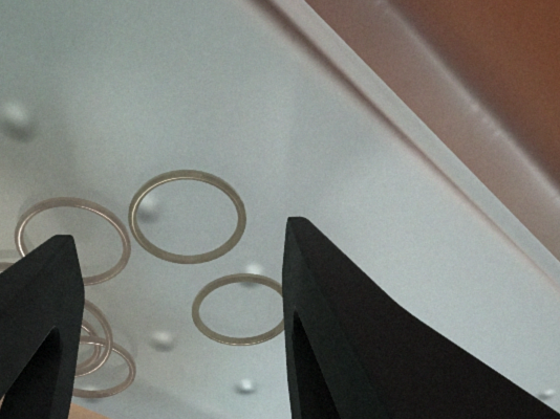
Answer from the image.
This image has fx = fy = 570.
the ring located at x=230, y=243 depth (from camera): 0.098 m
